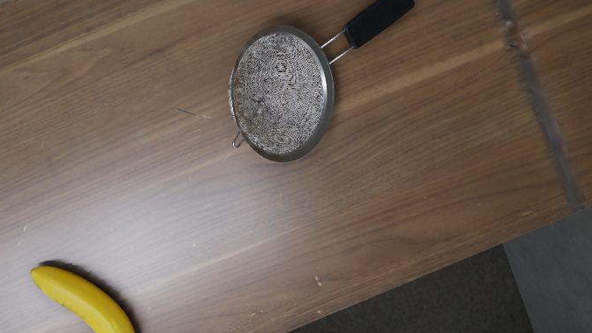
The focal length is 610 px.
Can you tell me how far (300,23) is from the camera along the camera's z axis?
684 mm

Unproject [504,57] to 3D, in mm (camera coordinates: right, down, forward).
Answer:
(241, -126, 710)

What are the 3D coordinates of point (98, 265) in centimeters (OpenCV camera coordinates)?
(-22.2, 11.1, 67.9)

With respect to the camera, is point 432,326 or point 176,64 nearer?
point 176,64

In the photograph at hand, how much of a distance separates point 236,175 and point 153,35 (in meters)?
0.18

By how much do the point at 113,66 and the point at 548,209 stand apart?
1.736 feet

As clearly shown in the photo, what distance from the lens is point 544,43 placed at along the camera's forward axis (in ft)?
2.34

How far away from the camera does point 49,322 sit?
0.68 metres

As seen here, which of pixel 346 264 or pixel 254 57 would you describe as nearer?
pixel 254 57

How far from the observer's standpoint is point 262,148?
627mm

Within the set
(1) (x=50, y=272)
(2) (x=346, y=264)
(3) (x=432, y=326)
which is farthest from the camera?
(3) (x=432, y=326)

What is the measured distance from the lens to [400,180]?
707 mm

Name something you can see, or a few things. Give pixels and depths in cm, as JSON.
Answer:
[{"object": "yellow banana", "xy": [85, 301], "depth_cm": 64.4}, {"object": "silver sieve", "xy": [354, 33], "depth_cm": 66.5}]

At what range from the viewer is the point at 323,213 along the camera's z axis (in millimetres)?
701

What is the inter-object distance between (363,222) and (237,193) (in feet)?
0.49

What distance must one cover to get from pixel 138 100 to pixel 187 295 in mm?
228

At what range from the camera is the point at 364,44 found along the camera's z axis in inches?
26.59

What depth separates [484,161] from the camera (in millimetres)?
716
